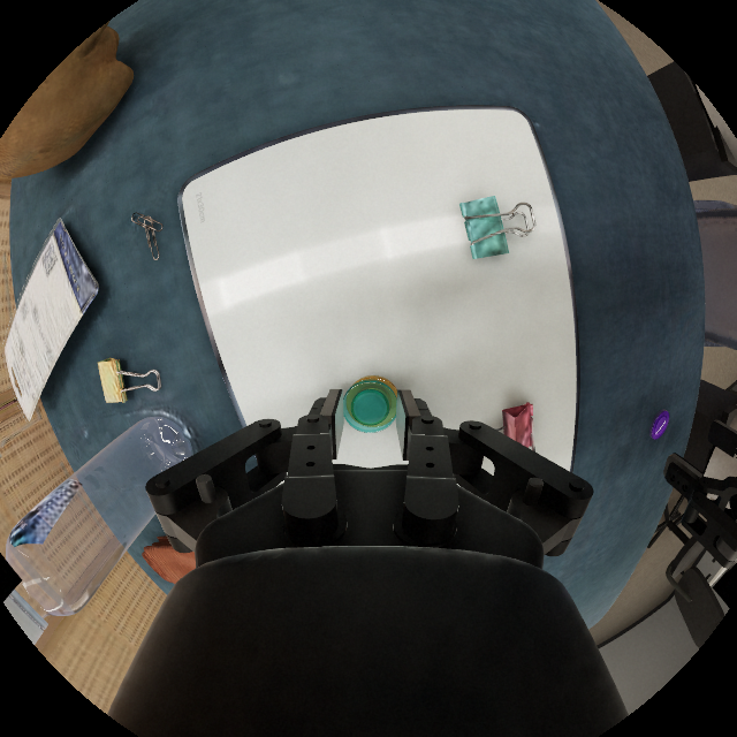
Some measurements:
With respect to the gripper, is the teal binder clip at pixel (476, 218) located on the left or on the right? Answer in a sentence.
With the gripper as reference, the teal binder clip at pixel (476, 218) sits to the right.
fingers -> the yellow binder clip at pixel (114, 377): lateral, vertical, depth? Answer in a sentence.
Reaching the yellow binder clip at pixel (114, 377) means the fingers travel 186 millimetres left, 13 millimetres up and 11 millimetres forward.
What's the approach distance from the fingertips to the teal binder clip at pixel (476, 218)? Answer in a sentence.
The teal binder clip at pixel (476, 218) lies ahead of the gripper tips, along the gripper axis, by 7 millimetres.
